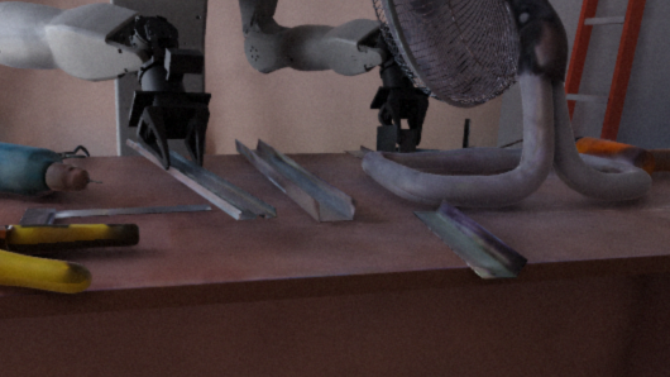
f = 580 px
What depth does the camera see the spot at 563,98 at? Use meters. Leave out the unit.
0.788

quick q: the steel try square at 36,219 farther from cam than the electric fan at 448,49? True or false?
False.

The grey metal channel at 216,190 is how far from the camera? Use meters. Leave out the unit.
0.616

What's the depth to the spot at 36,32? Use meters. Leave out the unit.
0.834

